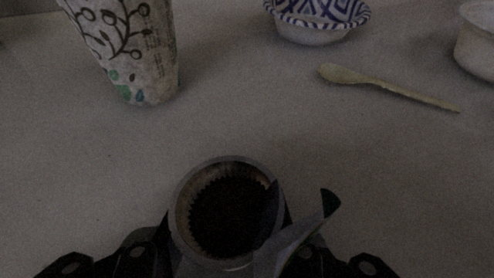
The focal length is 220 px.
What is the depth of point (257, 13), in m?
0.382
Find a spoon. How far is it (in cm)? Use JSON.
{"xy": [338, 72], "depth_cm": 25.2}
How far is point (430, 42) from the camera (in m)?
0.319
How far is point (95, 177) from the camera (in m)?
0.158
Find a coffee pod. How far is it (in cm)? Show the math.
Location: (231, 228)
Edges: (227, 270), (268, 169)
Apparent size = sqrt((268 - 227)^2 + (270 - 169)^2) = 109 px
True size: about 4.5 cm
Distance from the camera = focal length * true size / apparent size = 220 * 4.5 / 109 = 9.1 cm
